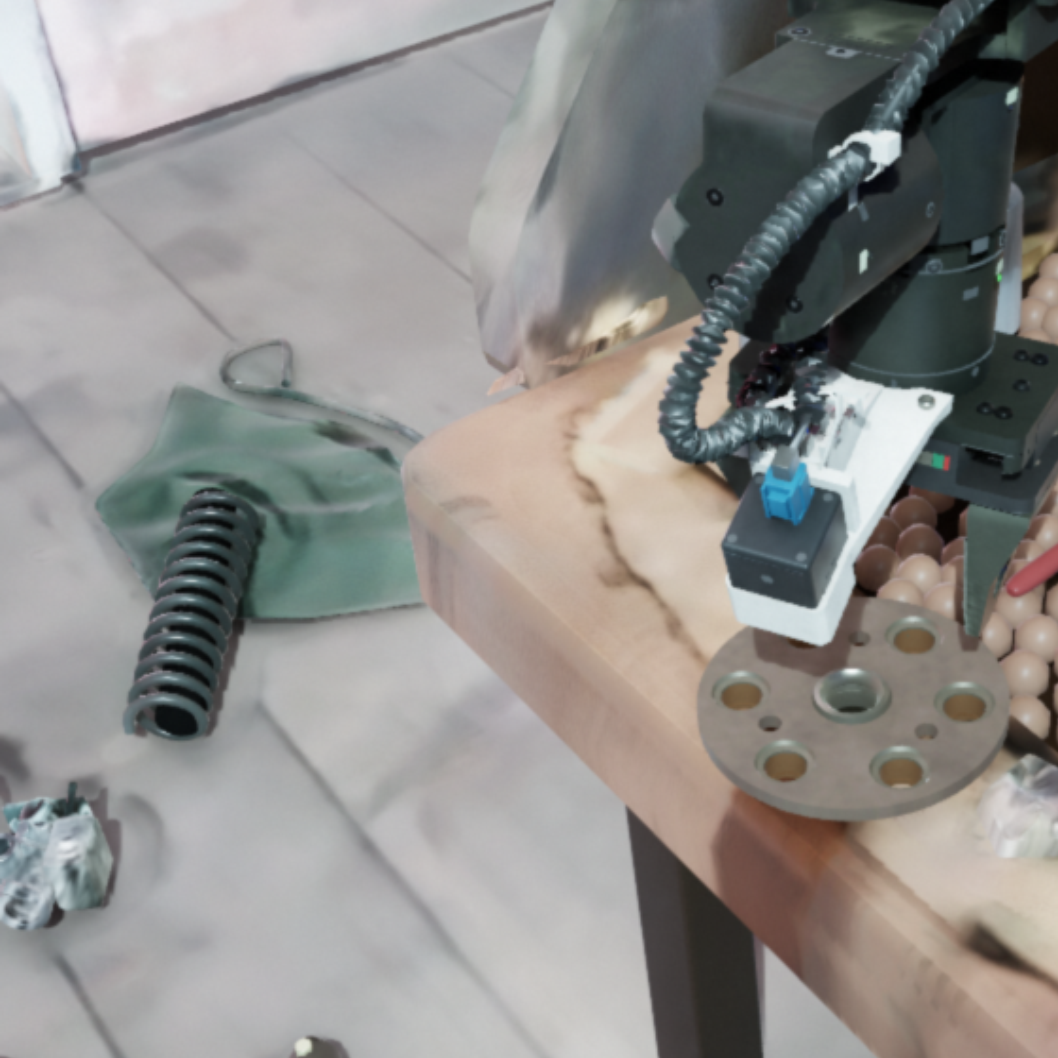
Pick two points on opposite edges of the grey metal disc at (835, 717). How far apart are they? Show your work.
Actual size ≈ 11.7 cm
Opposite edges: (706, 753), (1003, 671)
Apparent size = sqrt((1003 - 706)^2 + (753 - 671)^2) = 308 px
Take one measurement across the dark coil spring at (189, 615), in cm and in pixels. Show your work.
Actual size ≈ 5.7 cm
Opposite edges: (153, 606), (232, 626)
Apparent size = sqrt((232 - 153)^2 + (626 - 606)^2) = 81 px
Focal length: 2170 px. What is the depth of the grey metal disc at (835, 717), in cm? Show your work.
Depth = focal length * actual size / apparent size = 2170 * 11.7 / 308 = 82.4 cm
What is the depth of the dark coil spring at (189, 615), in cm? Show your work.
Depth = focal length * actual size / apparent size = 2170 * 5.7 / 81 = 152.7 cm
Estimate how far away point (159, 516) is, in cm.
168.3
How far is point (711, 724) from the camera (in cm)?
80.3
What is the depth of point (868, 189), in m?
0.600
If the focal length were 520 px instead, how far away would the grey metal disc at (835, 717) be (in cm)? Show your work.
Depth = focal length * actual size / apparent size = 520 * 11.7 / 308 = 19.8 cm
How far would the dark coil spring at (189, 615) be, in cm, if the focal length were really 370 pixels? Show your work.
Depth = focal length * actual size / apparent size = 370 * 5.7 / 81 = 26.0 cm
